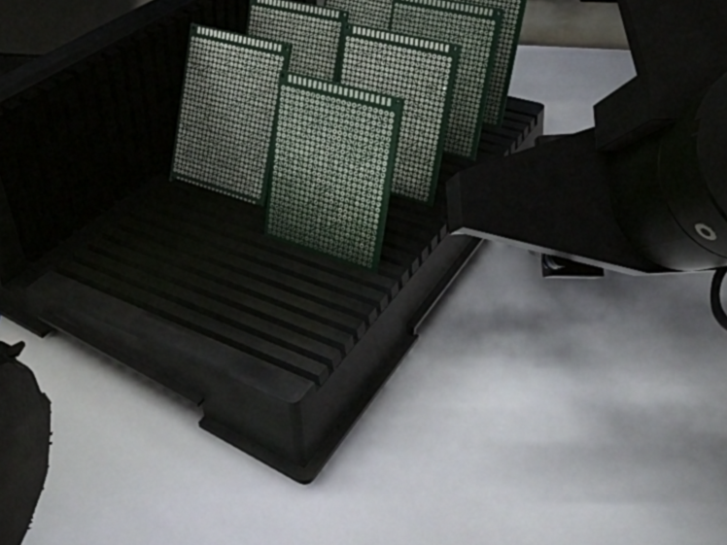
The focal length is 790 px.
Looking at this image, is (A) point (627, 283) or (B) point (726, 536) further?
(A) point (627, 283)

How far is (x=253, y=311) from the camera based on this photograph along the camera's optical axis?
32.7cm

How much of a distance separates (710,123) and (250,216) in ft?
0.724

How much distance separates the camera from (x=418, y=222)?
0.367 meters

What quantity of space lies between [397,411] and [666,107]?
0.163 metres

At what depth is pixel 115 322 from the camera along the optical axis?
1.058 ft

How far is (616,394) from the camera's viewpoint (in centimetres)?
34.3

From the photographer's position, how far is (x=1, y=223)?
336 mm

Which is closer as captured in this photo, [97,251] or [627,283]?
[97,251]

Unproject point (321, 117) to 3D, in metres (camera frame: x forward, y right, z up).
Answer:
(0.334, -0.018, 0.066)

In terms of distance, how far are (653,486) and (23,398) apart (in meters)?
0.269

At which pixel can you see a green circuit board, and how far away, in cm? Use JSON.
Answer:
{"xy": [336, 215], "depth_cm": 34.3}

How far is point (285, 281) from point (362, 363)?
0.049 meters

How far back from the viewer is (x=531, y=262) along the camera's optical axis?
0.404m

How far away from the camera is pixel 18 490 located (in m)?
0.104

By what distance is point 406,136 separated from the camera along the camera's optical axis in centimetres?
37.5

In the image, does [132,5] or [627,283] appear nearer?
[627,283]

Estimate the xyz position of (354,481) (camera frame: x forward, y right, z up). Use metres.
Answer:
(0.305, -0.004, -0.081)
